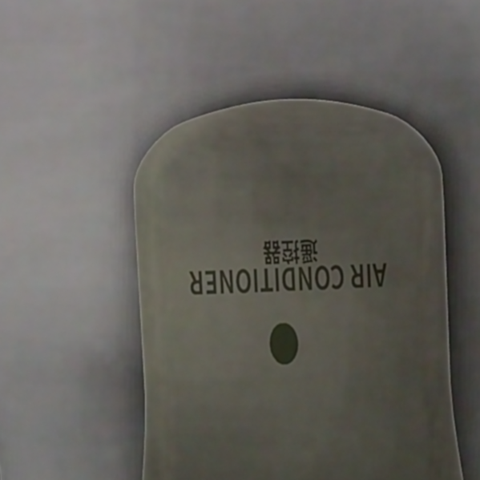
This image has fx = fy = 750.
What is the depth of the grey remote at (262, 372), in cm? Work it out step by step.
Real size ≈ 4.3 cm
Endpoints: (144, 374), (449, 370)
Size in the image = sqrt((449 - 144)^2 + (374 - 370)^2) = 305 px
Depth = focal length * real size / size in the image = 750 * 4.3 / 305 = 10.6 cm
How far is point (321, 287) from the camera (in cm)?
10.4
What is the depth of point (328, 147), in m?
0.103
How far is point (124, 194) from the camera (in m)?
0.121
